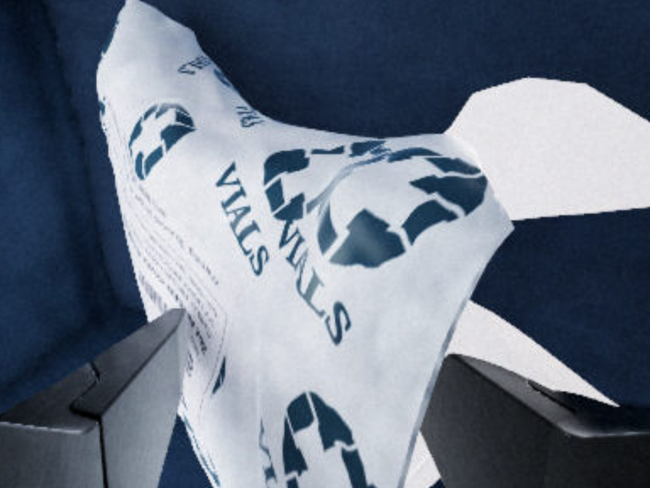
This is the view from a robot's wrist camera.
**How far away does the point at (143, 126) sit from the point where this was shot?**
9.8 cm.

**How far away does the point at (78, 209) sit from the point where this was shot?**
23.7 cm.

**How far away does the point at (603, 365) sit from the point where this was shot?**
19.8 cm.

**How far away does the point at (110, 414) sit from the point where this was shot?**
5.9 cm.

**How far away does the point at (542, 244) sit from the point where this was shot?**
18.4 cm.

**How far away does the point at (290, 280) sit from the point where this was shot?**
6.5 cm.

